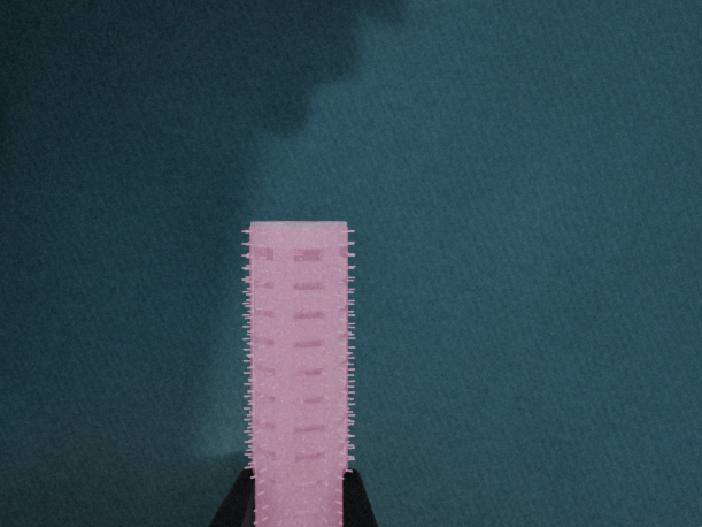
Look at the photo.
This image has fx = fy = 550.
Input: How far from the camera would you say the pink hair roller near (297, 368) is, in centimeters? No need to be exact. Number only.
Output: 11
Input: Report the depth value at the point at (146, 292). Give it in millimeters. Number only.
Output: 215
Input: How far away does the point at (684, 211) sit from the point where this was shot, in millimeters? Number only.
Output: 211
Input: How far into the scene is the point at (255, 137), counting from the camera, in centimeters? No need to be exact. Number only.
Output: 21
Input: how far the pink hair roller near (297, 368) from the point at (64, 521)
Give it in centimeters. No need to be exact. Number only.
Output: 18
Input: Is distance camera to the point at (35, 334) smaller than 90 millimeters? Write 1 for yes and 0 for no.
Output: 0
